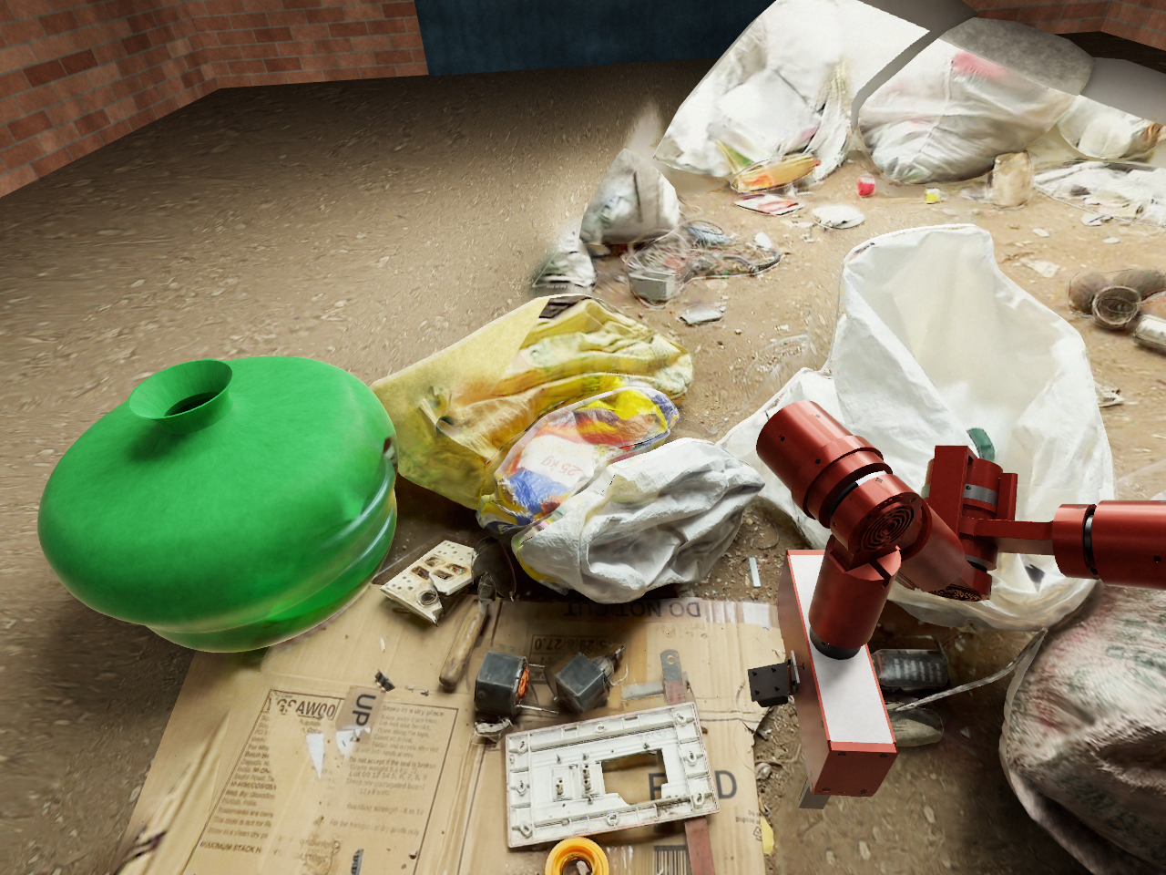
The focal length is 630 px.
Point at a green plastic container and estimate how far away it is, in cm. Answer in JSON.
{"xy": [233, 561], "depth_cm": 75.2}
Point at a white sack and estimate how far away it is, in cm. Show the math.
Position in the image: (680, 486)
Endpoints: (604, 471), (686, 583)
Size in the image = sqrt((686 - 604)^2 + (583 - 471)^2) = 139 px
Actual size: about 20.1 cm
Distance = focal length * actual size / size in the image = 630 * 20.1 / 139 = 91.1 cm
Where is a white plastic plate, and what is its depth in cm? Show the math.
Position in the image: (554, 791)
Endpoints: (506, 792), (707, 756)
Size in the image = sqrt((707 - 506)^2 + (792 - 756)^2) = 204 px
Actual size: about 24.2 cm
Distance = focal length * actual size / size in the image = 630 * 24.2 / 204 = 74.7 cm
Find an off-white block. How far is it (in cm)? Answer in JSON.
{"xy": [428, 596], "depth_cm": 92.5}
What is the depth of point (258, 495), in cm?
77.9
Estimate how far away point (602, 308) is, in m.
1.341
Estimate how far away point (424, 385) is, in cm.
107.7
